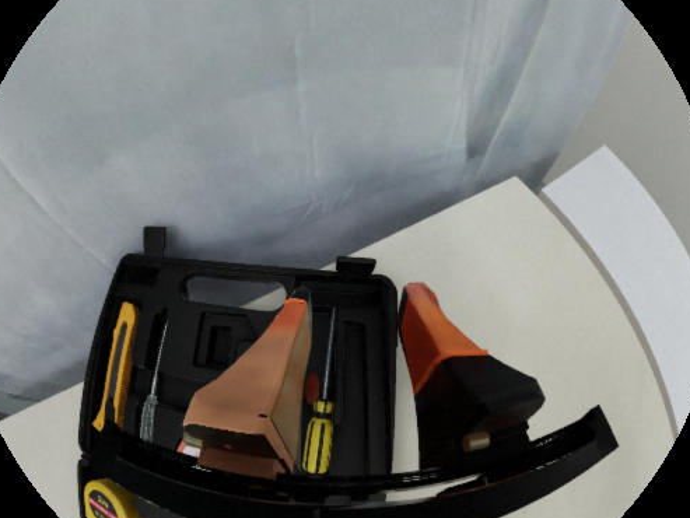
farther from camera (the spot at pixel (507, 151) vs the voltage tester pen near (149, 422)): The spot at pixel (507, 151)
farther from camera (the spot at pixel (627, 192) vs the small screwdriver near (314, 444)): The spot at pixel (627, 192)
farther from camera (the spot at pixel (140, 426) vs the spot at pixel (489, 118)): The spot at pixel (489, 118)
